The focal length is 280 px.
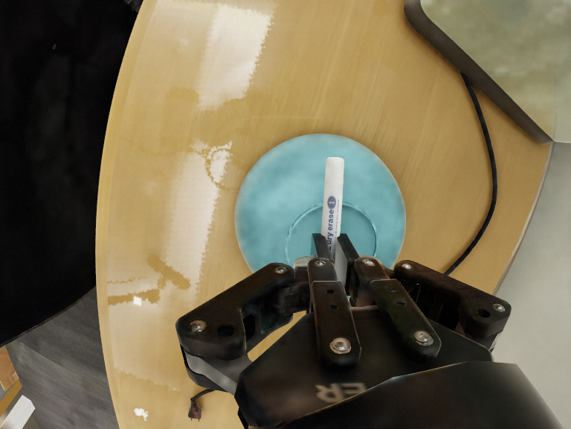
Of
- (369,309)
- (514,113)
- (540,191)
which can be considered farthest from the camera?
(540,191)

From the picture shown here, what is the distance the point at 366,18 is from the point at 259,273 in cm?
25.6

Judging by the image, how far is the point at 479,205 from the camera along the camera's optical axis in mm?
282

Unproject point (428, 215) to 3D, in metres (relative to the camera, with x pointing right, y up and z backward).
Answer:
(0.158, -0.001, -0.283)

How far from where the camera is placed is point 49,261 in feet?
0.913

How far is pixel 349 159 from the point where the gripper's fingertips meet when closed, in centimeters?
7.9

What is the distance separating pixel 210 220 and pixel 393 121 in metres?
0.208

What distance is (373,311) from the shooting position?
0.095 metres

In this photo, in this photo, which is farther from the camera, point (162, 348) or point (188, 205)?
point (162, 348)

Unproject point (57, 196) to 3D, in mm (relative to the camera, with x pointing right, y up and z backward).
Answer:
(-330, 26, -314)

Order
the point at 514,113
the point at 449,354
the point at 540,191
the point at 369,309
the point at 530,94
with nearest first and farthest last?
1. the point at 449,354
2. the point at 369,309
3. the point at 530,94
4. the point at 514,113
5. the point at 540,191

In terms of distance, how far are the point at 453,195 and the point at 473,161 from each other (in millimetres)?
47

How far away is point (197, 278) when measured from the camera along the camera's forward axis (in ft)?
0.973

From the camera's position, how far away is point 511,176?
0.272m

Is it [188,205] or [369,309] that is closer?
[369,309]

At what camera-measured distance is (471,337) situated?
83 mm

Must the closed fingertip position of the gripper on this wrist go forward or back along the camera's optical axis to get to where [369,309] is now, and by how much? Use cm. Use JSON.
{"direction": "back", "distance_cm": 7.7}

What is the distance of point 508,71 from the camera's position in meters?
0.179

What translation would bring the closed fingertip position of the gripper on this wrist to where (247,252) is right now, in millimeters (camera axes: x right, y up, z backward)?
(-59, -11, -62)

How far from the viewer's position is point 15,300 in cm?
21.6

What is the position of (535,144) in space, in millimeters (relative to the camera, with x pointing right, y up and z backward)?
(330, 93, -260)

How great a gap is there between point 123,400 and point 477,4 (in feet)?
2.312

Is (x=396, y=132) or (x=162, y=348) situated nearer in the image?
(x=396, y=132)

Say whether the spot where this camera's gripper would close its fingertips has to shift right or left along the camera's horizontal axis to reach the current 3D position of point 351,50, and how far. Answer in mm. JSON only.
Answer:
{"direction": "right", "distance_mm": 36}

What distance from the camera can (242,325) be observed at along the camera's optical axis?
8.5cm

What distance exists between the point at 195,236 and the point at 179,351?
177mm

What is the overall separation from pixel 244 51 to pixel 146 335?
35.8cm
